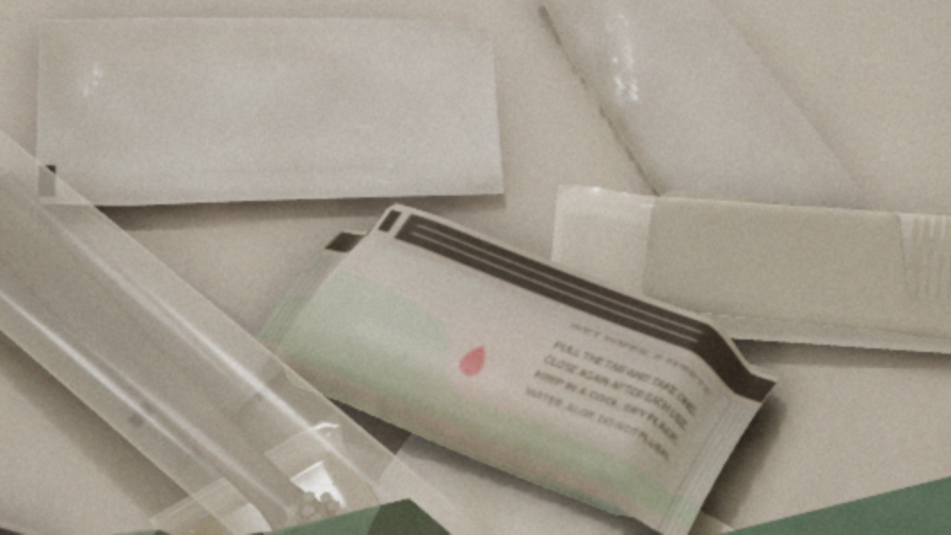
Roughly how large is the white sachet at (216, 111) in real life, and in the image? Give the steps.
Real size ≈ 9.3 cm
Edges: (37, 111), (497, 111)
Apparent size = 497 - 37 = 460 px
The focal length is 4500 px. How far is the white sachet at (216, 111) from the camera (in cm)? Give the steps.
Depth = focal length · real size / apparent size = 4500 · 9.3 / 460 = 91.0 cm
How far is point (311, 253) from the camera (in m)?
0.894
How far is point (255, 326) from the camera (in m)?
0.882
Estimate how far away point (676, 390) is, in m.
0.847
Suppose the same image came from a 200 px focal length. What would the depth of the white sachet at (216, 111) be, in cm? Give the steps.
Depth = focal length · real size / apparent size = 200 · 9.3 / 460 = 4.0 cm
